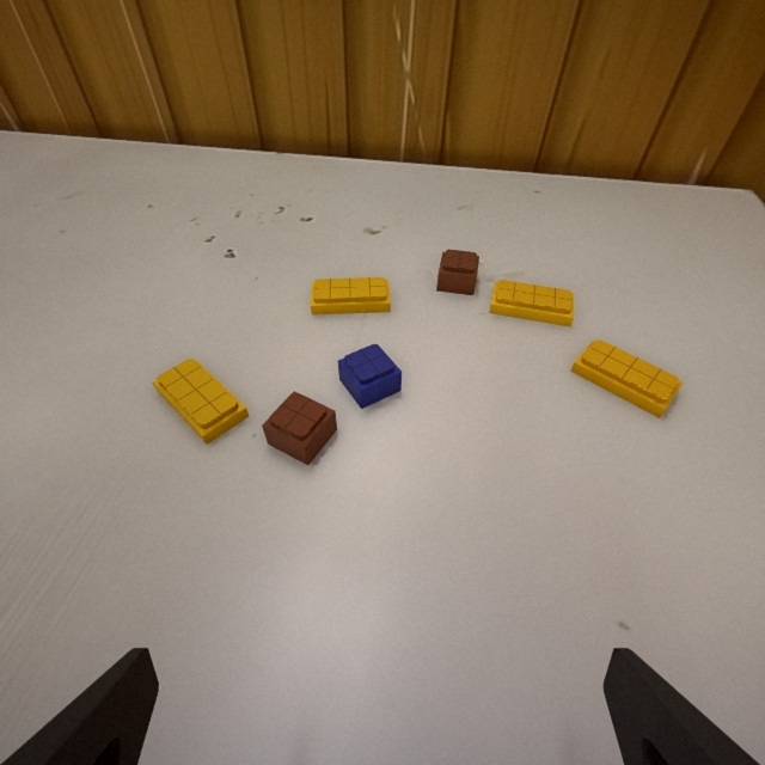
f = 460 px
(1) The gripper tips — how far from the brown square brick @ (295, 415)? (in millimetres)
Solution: 185 mm
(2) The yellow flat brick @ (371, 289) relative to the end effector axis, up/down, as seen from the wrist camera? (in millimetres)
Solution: Up: 14 mm
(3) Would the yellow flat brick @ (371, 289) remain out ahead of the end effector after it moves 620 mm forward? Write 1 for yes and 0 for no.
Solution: 0
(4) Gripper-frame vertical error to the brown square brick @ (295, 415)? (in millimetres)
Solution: Down: 32 mm
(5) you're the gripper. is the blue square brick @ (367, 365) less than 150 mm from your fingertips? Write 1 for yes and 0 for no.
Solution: 0
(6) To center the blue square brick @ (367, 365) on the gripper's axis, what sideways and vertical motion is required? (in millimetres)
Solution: Left: 9 mm; down: 15 mm
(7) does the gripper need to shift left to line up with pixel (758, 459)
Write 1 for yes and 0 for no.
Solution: 0
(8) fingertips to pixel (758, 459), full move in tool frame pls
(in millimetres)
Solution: Right: 230 mm; down: 61 mm; forward: 172 mm
